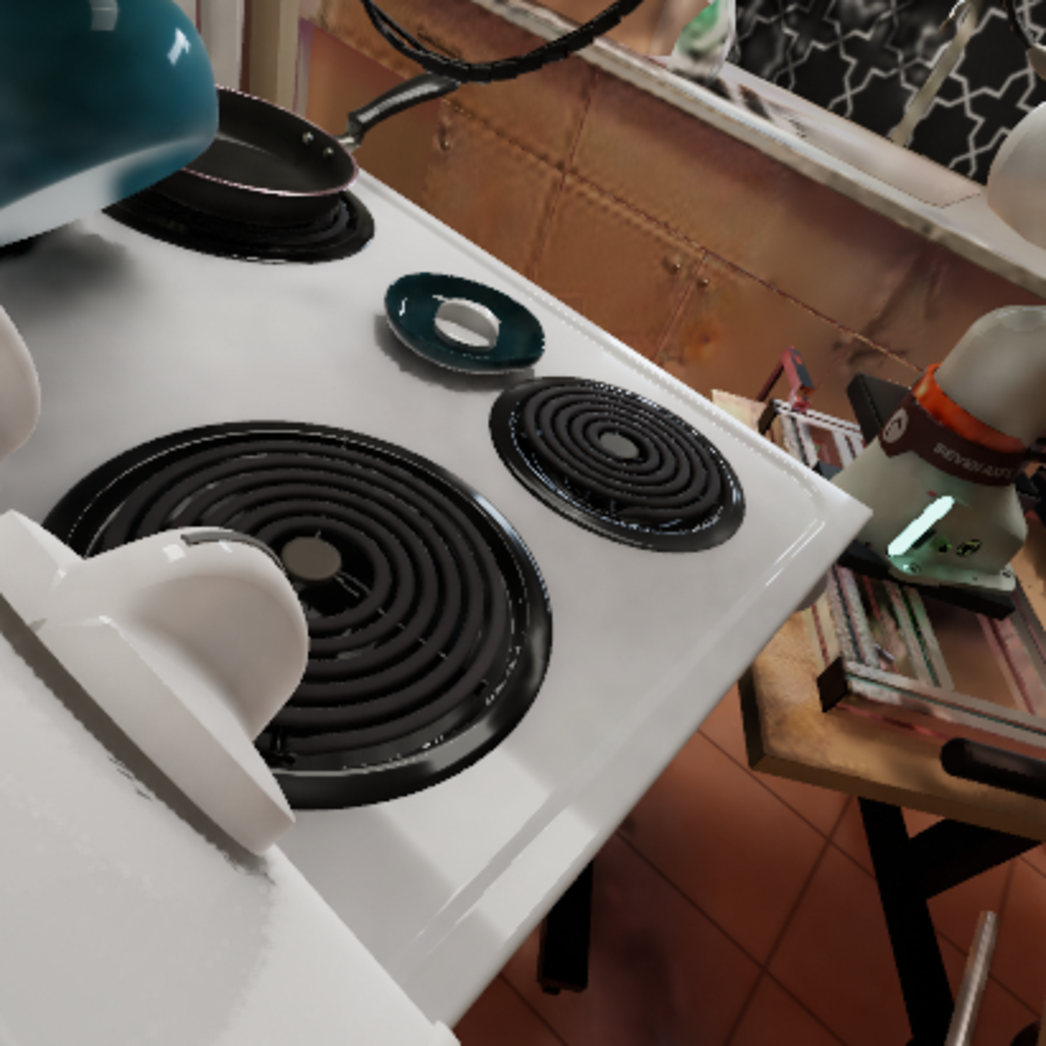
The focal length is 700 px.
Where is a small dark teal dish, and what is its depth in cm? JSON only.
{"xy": [525, 344], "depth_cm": 56.0}
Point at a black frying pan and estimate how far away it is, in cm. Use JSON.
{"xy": [288, 151], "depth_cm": 65.7}
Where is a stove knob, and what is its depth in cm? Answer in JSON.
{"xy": [192, 614], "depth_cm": 7.4}
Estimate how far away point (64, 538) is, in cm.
32.0
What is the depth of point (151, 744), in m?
0.066
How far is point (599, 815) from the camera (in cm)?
30.1
